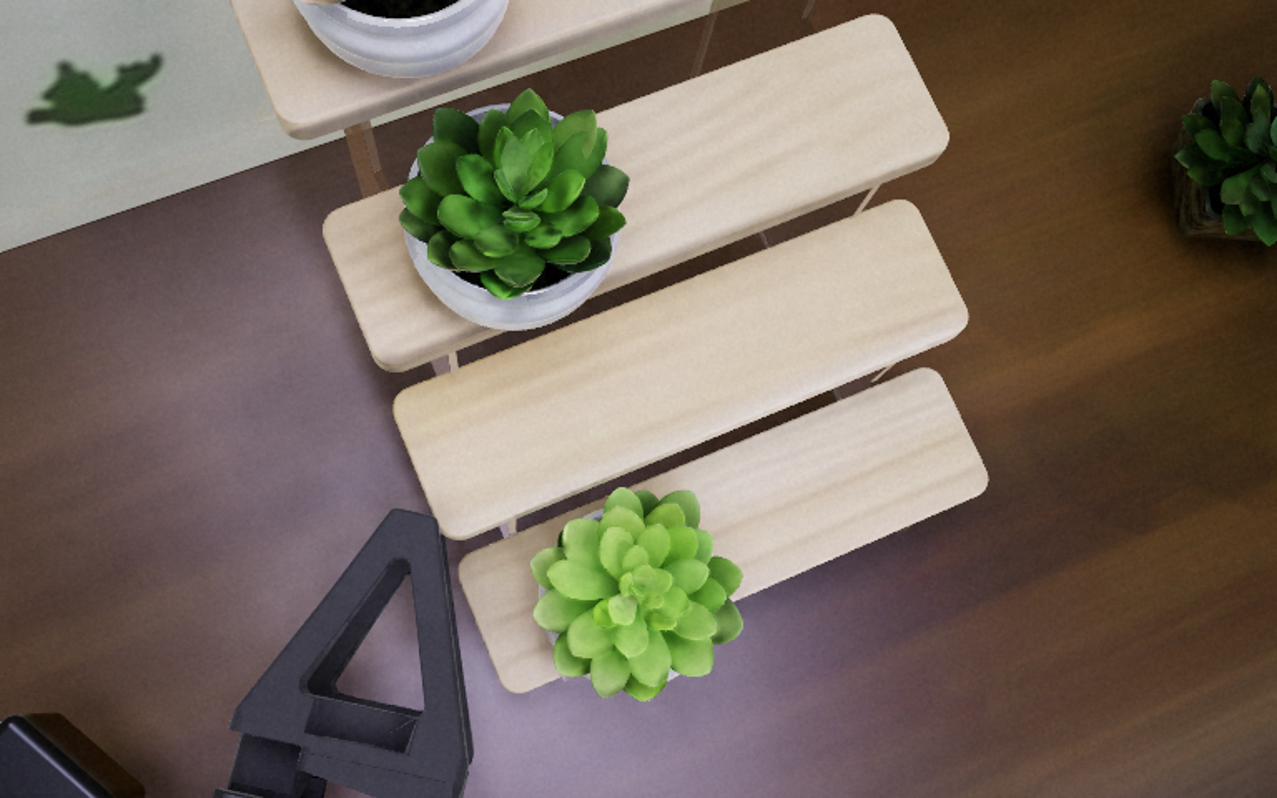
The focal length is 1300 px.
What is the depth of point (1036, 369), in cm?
56.3
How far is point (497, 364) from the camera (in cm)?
43.7
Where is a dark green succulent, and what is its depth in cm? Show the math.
Position in the image: (524, 220)
Edge pixels: (472, 322), (546, 109)
Size in the image = √((546 − 472)² + (322 − 109)²) = 225 px
Real size ≈ 6.2 cm
Distance from the camera = focal length × real size / size in the image = 1300 × 6.2 / 225 = 35.8 cm
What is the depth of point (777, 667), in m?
0.523
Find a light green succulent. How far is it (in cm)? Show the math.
Position in the image: (644, 622)
Edge pixels: (553, 647), (713, 550)
Size in the image = √((713 − 553)² + (647 − 550)²) = 187 px
Real size ≈ 6.0 cm
Distance from the camera = focal length × real size / size in the image = 1300 × 6.0 / 187 = 41.7 cm
